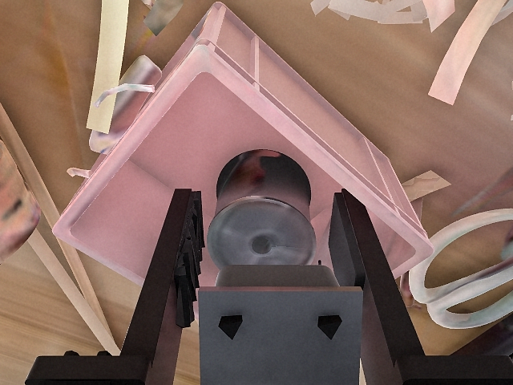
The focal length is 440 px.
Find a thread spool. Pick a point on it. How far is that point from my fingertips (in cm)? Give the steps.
Where the fingertips would meet: at (266, 218), depth ≈ 17.8 cm
Thread spool: at (246, 204), depth ≈ 17.6 cm
Forward = object depth - fingertip depth = 17.6 - 17.8 = -0.2 cm
Right of the fingertips ≈ -0.8 cm
Down from the fingertips ≈ -0.6 cm
Straight-line distance = √(forward² + right² + down²) = √((-0.2)² + (-0.8)² + (-0.6)²) = 1.0 cm
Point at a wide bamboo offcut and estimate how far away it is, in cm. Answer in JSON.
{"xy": [434, 182], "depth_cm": 21.1}
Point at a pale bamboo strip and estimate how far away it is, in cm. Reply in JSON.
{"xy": [89, 319], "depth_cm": 26.5}
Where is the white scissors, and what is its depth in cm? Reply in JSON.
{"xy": [495, 276], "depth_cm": 24.1}
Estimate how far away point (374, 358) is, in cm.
12.3
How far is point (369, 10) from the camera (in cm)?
16.0
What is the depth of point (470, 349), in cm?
28.0
